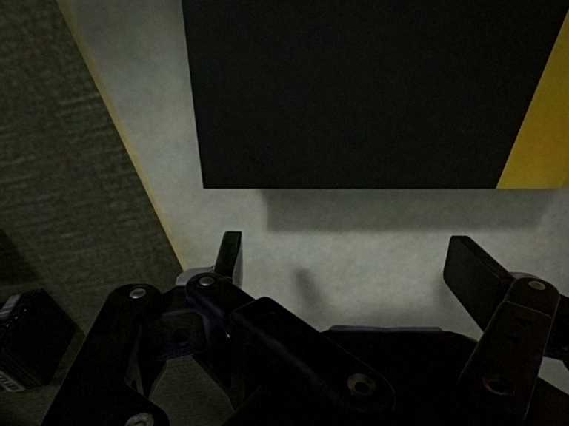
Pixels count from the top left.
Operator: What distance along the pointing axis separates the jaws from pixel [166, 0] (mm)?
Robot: Approx. 24 millimeters.
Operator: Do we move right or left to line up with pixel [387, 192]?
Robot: Pretty sure it's right.
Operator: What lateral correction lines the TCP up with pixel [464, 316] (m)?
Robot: My estimate is 0.109 meters to the right.
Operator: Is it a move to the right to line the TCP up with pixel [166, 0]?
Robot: Nope
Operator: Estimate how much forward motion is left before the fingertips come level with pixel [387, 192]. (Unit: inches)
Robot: Roughly 1.9 inches.
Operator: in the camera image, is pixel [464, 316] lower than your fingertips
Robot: Yep.
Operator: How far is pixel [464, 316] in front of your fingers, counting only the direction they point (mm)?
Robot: Approx. 77 millimeters.
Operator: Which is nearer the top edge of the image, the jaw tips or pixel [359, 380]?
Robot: The jaw tips are nearer the top of the image than pixel [359, 380].
